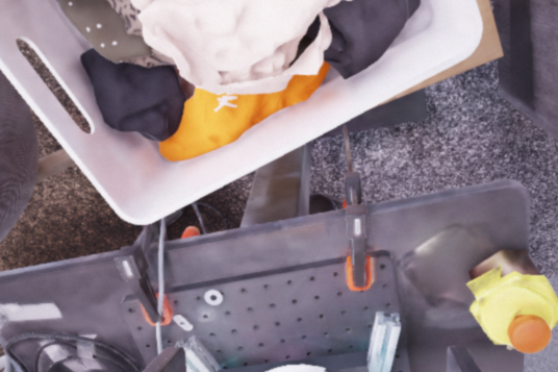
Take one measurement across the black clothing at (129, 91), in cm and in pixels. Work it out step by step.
Real size ≈ 7.2 cm
Edges: (121, 131), (136, 64)
Size in pixels = √((136 − 121)² + (131 − 64)²) = 69 px
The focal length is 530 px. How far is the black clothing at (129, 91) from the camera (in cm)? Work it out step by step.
Distance = focal length × real size ÷ size in pixels = 530 × 7.2 ÷ 69 = 55.3 cm
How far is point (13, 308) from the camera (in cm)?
59.1
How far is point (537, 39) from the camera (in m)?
0.96
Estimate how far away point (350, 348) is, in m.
0.62
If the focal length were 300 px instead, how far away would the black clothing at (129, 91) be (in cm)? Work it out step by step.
Distance = focal length × real size ÷ size in pixels = 300 × 7.2 ÷ 69 = 31.3 cm
